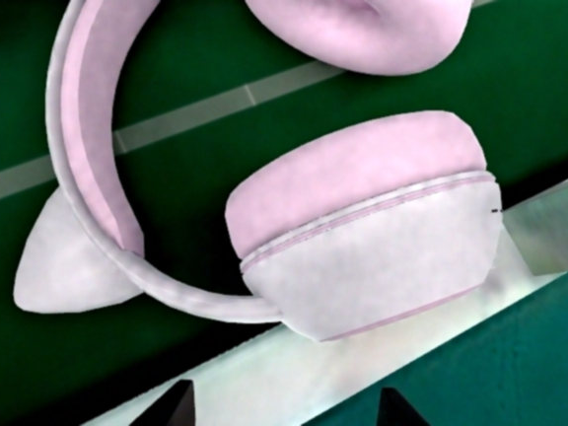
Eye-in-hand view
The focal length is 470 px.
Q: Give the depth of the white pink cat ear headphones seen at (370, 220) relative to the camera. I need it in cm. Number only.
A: 13.8
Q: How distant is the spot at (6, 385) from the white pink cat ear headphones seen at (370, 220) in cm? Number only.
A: 15.8
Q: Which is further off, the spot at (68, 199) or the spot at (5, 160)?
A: spot at (5, 160)
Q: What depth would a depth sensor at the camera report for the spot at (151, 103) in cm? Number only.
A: 22.4
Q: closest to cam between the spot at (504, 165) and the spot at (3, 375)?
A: spot at (3, 375)
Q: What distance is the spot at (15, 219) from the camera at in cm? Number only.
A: 20.4
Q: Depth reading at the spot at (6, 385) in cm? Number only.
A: 19.0
